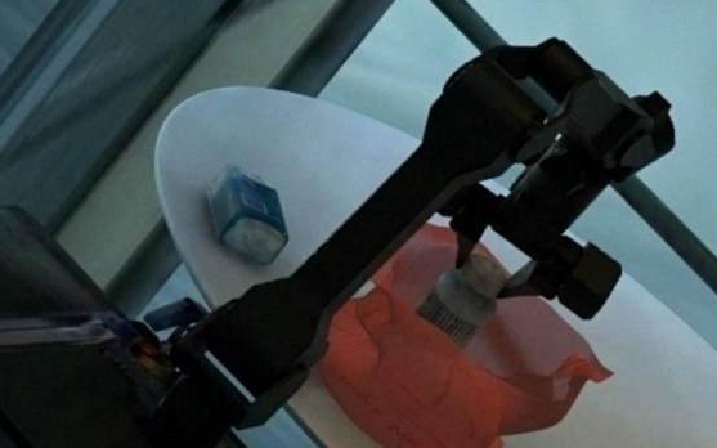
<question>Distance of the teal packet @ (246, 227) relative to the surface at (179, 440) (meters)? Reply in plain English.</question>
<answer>Measured point to point, the surface at (179, 440) and the teal packet @ (246, 227) are 0.54 metres apart.</answer>
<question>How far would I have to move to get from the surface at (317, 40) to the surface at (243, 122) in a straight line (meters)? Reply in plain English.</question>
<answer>The 3D distance between the surface at (317, 40) and the surface at (243, 122) comes to 1.14 metres.</answer>
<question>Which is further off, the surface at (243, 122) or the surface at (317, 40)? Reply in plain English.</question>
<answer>Of the two, the surface at (243, 122) and the surface at (317, 40), the farther is the surface at (317, 40).</answer>
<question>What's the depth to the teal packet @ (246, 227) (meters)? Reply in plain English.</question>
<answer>The image puts the teal packet @ (246, 227) at a depth of 4.42 metres.</answer>
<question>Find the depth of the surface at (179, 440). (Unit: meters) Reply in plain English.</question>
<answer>As far as I can tell, the surface at (179, 440) is 3.90 metres from the camera.</answer>
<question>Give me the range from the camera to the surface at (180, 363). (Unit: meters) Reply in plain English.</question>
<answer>Along the camera's viewing axis, the surface at (180, 363) is 3.91 metres out.</answer>
